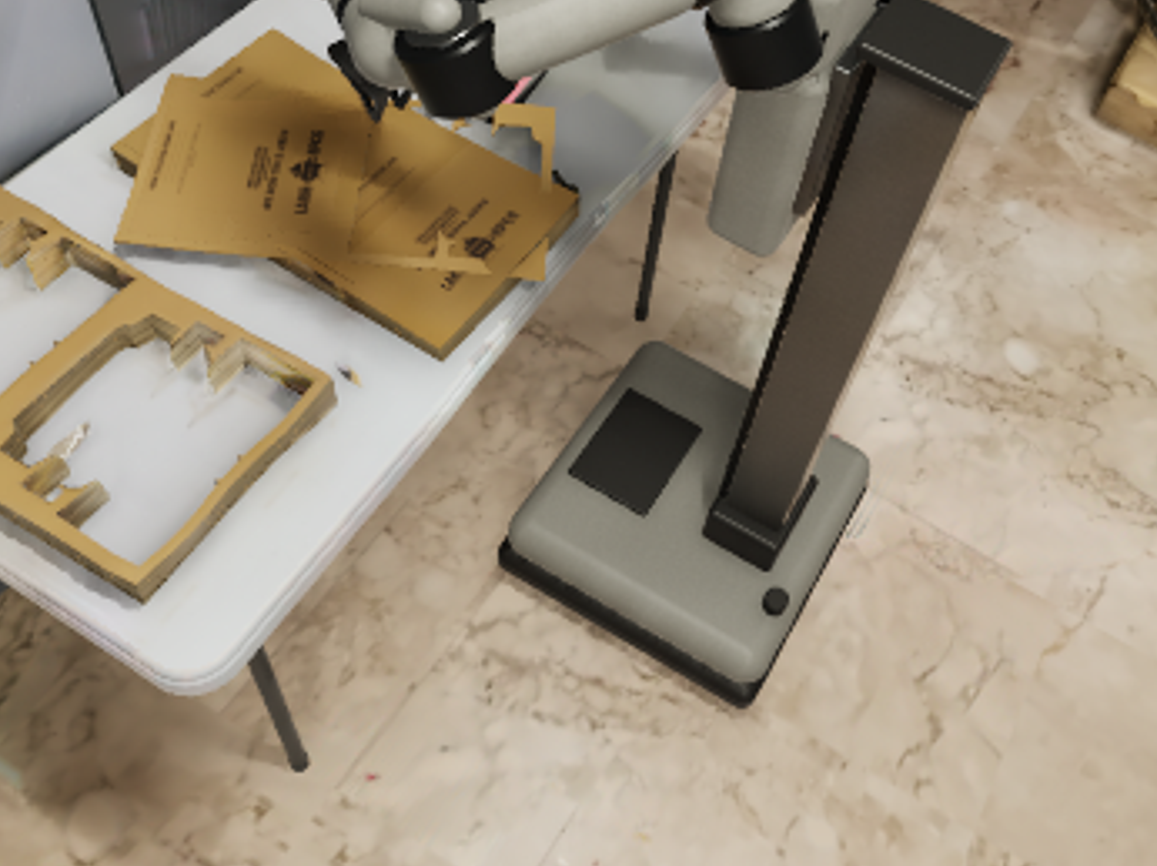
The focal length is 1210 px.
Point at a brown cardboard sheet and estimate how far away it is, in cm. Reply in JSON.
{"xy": [239, 168], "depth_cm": 149.7}
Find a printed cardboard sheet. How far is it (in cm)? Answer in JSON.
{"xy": [449, 188], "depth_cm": 153.4}
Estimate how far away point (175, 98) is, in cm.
153.5
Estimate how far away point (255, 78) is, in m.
1.59
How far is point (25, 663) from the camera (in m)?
1.86
